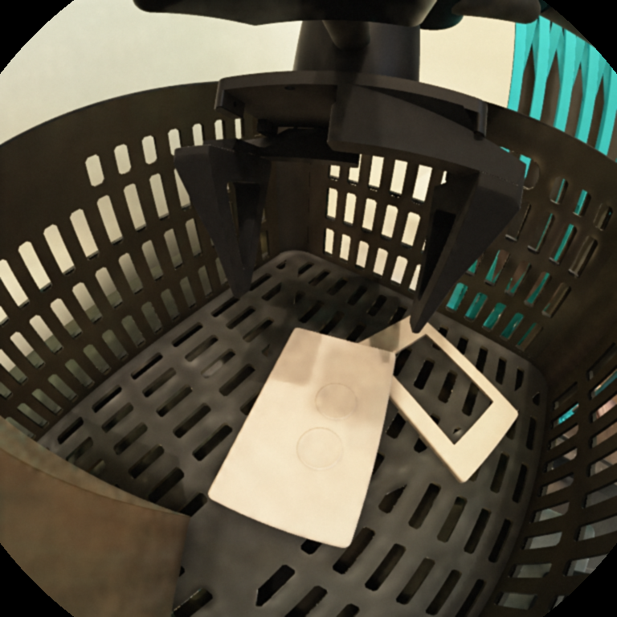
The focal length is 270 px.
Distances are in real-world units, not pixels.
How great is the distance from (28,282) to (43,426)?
0.377 feet

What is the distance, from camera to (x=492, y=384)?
161 mm

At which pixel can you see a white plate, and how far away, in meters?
[300,481], 0.107 meters

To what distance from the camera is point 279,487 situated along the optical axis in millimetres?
105

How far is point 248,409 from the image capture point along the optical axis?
18.8 cm

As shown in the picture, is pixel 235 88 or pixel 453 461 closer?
pixel 235 88

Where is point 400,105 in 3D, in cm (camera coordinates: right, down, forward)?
(3.0, -6.5, 6.5)

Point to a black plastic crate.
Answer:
(28,203)

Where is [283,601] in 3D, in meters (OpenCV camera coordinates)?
(-0.012, 0.142, 0.073)

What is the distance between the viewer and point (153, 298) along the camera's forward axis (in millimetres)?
173

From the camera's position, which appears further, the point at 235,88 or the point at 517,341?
the point at 517,341

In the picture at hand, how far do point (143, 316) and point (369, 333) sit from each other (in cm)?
17.2

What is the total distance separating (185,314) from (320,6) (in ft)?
0.713

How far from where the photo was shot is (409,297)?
0.761 ft

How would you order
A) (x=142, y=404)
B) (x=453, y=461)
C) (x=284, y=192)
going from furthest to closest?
1. (x=284, y=192)
2. (x=142, y=404)
3. (x=453, y=461)

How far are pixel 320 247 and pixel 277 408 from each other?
0.178 metres

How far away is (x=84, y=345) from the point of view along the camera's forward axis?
135 mm

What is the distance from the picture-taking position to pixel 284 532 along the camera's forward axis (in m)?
0.102

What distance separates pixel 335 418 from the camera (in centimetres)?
13.2
